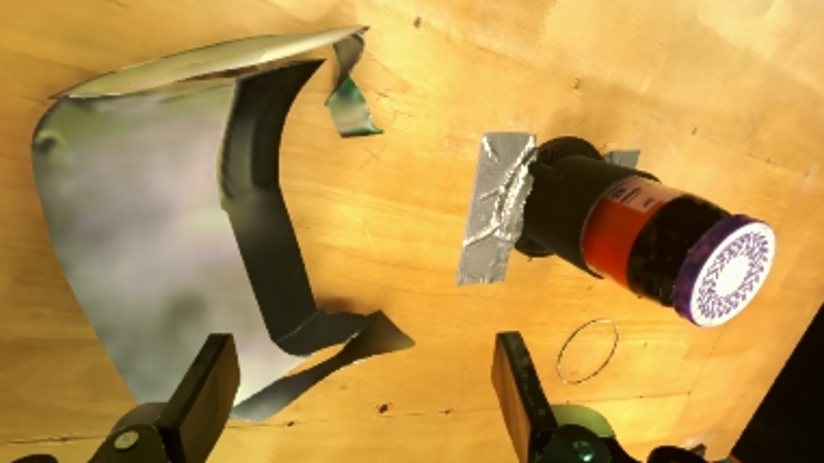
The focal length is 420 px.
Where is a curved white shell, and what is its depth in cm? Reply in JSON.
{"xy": [197, 176], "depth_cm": 17.3}
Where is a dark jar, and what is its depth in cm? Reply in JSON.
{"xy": [639, 210], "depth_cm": 24.6}
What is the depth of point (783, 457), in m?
0.753
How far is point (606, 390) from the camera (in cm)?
47.7
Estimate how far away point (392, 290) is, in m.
0.316
